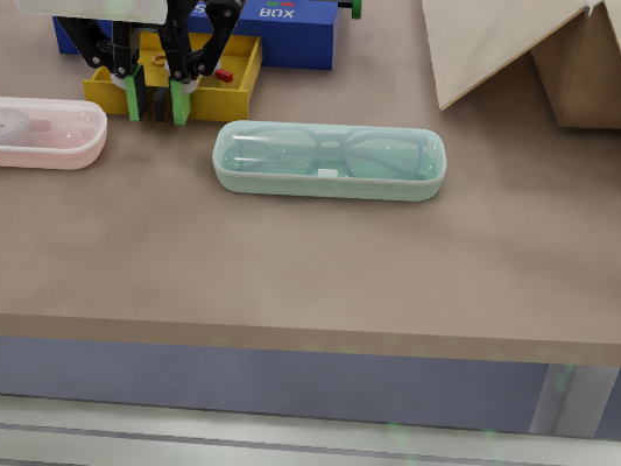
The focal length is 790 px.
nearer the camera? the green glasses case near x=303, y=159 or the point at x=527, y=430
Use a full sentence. Looking at the green glasses case near x=303, y=159 and the point at x=527, y=430, what sits nearer the lens is the green glasses case near x=303, y=159.
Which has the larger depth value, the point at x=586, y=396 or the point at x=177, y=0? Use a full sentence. Of the point at x=586, y=396 and the point at x=177, y=0, the one farther from the camera is the point at x=586, y=396.
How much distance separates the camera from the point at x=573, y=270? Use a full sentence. The estimated depth of the point at x=573, y=270 from the camera is 49.6 cm.
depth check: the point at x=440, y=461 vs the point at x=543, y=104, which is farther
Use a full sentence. Given the point at x=440, y=461 and the point at x=543, y=104, the farther one from the lens is the point at x=543, y=104.
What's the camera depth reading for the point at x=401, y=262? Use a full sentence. The distance from the camera to the point at x=401, y=262 is 50.0 cm.
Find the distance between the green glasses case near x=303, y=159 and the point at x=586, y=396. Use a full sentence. The straight-line distance between the green glasses case near x=303, y=159 and the point at x=586, y=396 is 51.9 cm.
